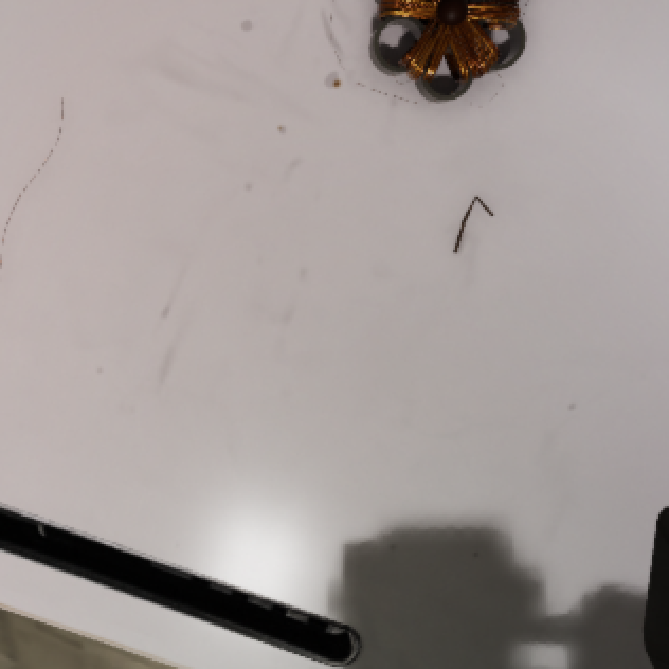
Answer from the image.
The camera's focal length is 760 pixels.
### How far does pixel column 464, row 1 lie from the point of view of this shot?
[A] 2316 millimeters
[B] 299 millimeters
[C] 1171 millimeters
[D] 592 millimeters
[B]

### Any idea how far pixel column 500, row 22 is from the copper-wound grey flower ring @ column 437, row 9?
[A] 17 millimeters
[B] 9 millimeters
[C] 31 millimeters
[D] 5 millimeters
[C]

### Depth estimate for the copper-wound grey flower ring @ column 437, row 9, please.
[A] 299 millimeters
[B] 173 millimeters
[C] 100 millimeters
[A]

### what is distance between pixel column 426, row 1 and pixel column 464, row 1
[A] 19 millimeters
[B] 9 millimeters
[C] 4 millimeters
[D] 2 millimeters
[A]

### I'd like the distance from the camera to pixel column 34, row 176.
[A] 312 millimeters
[B] 646 millimeters
[C] 449 millimeters
[A]

### How far back from the lens is pixel column 500, row 22?
[A] 314 millimeters
[B] 186 millimeters
[C] 895 millimeters
[D] 530 millimeters
[A]

